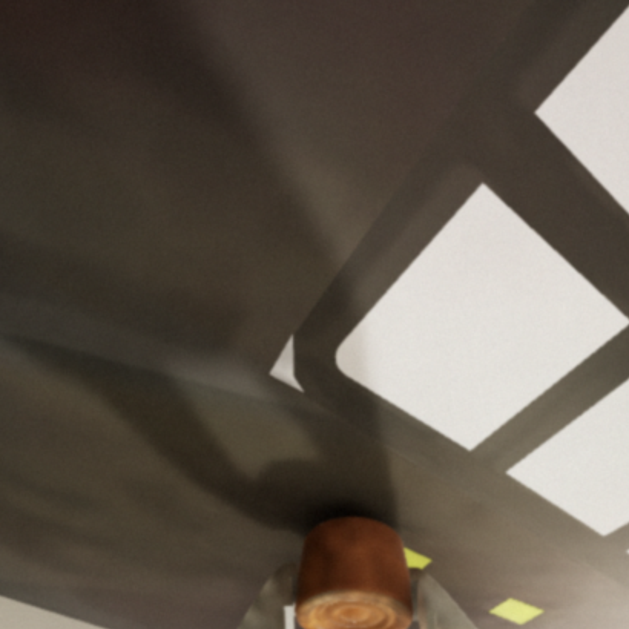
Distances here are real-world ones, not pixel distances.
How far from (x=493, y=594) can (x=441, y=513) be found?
0.178 ft

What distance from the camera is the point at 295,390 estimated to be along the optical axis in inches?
2.98

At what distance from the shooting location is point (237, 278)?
0.221 feet

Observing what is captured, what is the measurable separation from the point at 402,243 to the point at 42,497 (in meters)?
0.137

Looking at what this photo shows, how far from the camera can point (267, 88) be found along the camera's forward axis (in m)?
0.054

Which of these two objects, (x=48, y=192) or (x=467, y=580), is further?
(x=467, y=580)

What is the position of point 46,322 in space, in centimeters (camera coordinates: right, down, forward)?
(-6.3, 0.3, 7.7)

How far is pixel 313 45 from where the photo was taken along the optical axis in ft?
0.169

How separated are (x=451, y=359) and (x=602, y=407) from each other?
44 millimetres

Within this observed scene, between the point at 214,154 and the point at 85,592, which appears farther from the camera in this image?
the point at 85,592

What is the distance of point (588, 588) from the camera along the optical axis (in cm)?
9.2

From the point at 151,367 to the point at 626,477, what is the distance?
5.50 inches

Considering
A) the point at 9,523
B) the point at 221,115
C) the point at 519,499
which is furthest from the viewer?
the point at 9,523

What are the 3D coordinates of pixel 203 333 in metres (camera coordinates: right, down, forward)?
(-0.026, 0.005, 0.073)

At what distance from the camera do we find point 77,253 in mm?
70

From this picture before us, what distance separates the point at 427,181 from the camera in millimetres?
55

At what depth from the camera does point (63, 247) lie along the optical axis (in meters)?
0.070
